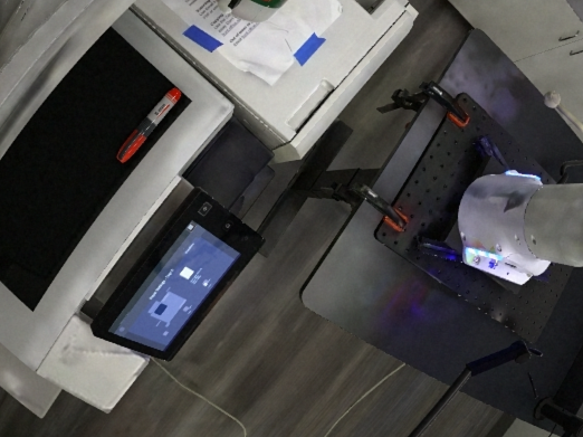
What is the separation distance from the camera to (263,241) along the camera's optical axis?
2.368ft

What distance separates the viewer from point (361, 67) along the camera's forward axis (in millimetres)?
688

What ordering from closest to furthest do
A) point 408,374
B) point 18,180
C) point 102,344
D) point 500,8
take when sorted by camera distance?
point 18,180 → point 102,344 → point 500,8 → point 408,374

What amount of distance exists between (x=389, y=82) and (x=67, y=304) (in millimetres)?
1560

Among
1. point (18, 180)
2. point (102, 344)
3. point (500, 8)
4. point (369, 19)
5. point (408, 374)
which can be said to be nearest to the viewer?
point (18, 180)

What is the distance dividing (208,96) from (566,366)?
3.165ft

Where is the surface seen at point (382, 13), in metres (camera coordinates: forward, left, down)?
(0.683, -0.160, -0.372)

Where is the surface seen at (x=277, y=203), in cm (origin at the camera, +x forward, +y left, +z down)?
(166.0, 5.5, -5.7)

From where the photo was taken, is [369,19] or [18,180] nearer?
[18,180]

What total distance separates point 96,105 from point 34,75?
33.6cm

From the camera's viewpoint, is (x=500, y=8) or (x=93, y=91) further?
(x=500, y=8)

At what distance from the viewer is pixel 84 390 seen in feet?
2.102

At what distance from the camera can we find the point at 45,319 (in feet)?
1.966

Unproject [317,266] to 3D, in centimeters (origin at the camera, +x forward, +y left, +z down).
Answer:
(65.3, -4.0, 7.5)

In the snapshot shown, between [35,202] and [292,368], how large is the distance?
1420 mm

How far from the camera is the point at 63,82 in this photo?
57.3cm

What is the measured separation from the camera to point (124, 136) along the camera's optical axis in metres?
0.603

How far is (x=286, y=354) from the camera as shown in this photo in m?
1.755

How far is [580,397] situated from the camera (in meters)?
0.730

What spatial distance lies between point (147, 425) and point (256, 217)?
42.18 inches

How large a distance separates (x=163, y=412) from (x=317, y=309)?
1397 mm

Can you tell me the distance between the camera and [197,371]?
1.688 m

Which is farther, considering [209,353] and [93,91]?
[209,353]
